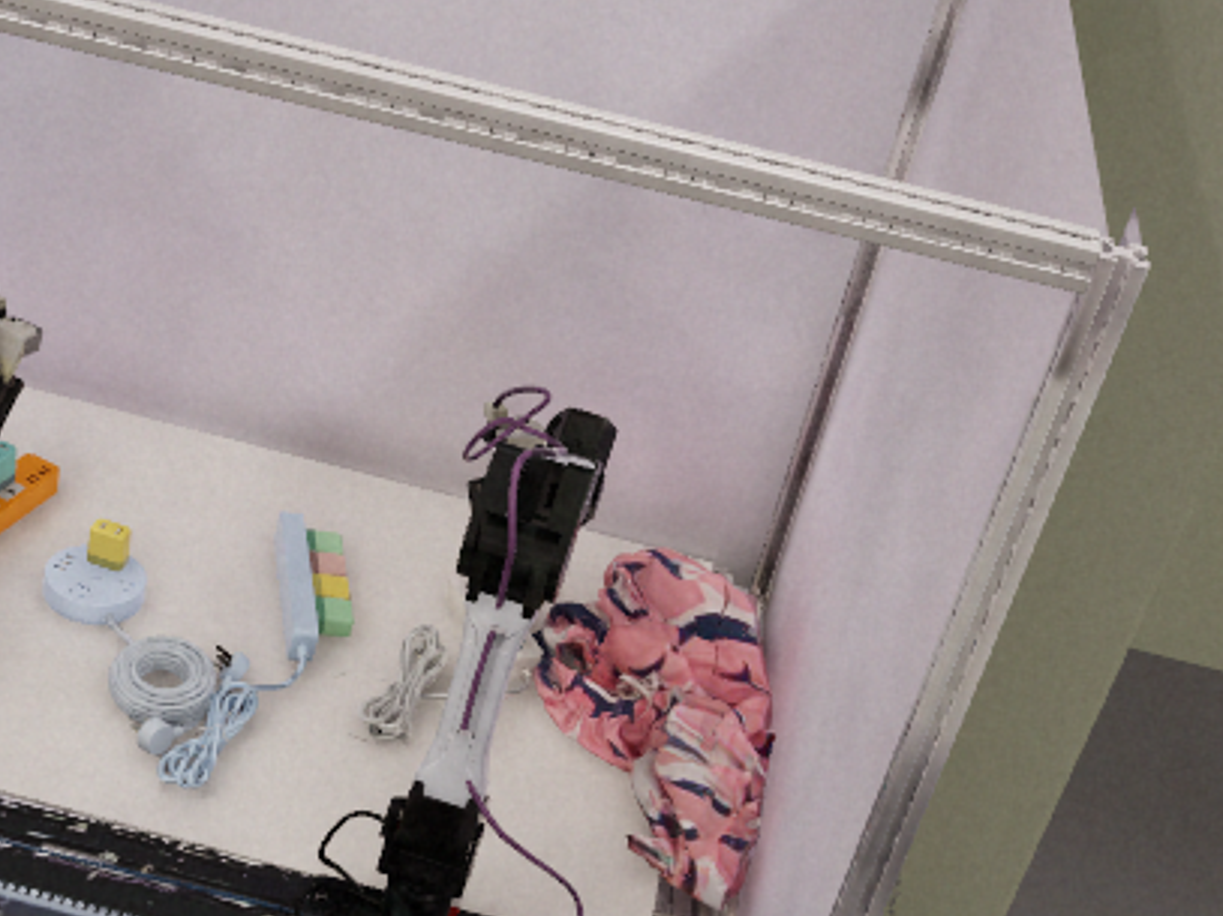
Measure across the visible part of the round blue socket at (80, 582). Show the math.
Physical size ≈ 10.9 cm
Edge pixels: (45, 574), (143, 599)
Apparent size = √((143 - 45)² + (599 - 574)²) = 101 px
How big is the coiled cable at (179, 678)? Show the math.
Physical size ≈ 10.7 cm
Edge pixels: (122, 711), (212, 660)
Apparent size = √((212 - 122)² + (711 - 660)²) = 103 px
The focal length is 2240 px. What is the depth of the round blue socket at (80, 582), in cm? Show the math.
Distance from the camera = focal length · physical size / apparent size = 2240 · 10.9 / 101 = 241.7 cm
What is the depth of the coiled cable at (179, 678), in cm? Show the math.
Distance from the camera = focal length · physical size / apparent size = 2240 · 10.7 / 103 = 232.7 cm
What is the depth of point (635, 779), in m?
2.289
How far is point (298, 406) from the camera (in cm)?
272.6
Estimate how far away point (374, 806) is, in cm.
223.8
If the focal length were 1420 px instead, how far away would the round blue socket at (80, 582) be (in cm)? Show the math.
Distance from the camera = focal length · physical size / apparent size = 1420 · 10.9 / 101 = 153.2 cm
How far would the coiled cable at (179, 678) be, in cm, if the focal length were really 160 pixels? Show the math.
Distance from the camera = focal length · physical size / apparent size = 160 · 10.7 / 103 = 16.6 cm
